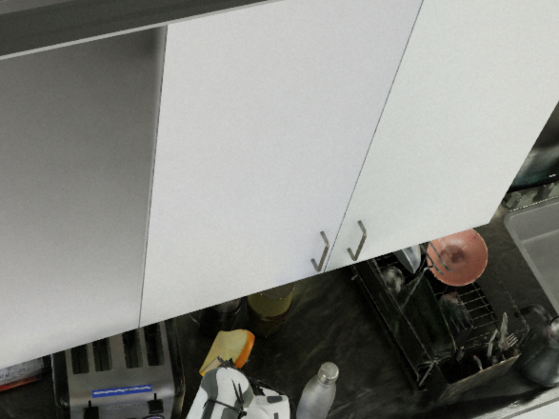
[request] How far do you reckon the grey kettle at pixel 550,370 is from the cupboard at pixel 531,3 (centimeters)? Use a full sentence.
[reply] The distance separating the grey kettle at pixel 550,370 and the cupboard at pixel 531,3 is roughly 119cm.
[request] depth from camera for the grey kettle at pixel 550,370
Measure in centimeters. Use a full sentence.
[reply] Seen from the camera, the grey kettle at pixel 550,370 lies at a depth of 264cm.
[request] Which is nearer in depth, the cupboard at pixel 531,3 or point 354,328? Use a full sentence.
[reply] Of the cupboard at pixel 531,3 and point 354,328, nearest the camera position is the cupboard at pixel 531,3.
[request] Estimate the distance from the camera to point 458,278. Measure in centimeters. Use a full sentence.
[reply] The distance between the lens and point 458,278 is 267cm.
[request] Which one is closer up, point 262,323 or point 188,35? Use a full sentence.
[reply] Depth-wise, of point 262,323 and point 188,35, the nearer is point 188,35.
[request] Which is farther away in this picture, point 174,229 or point 558,115? Use a full sentence.
[reply] Between point 174,229 and point 558,115, the one lying at greater depth is point 558,115.
[request] How far does point 263,15 lie from the point of view of this shot (centimeters)? Use a full sentence.
[reply] The camera depth at point 263,15 is 147cm.
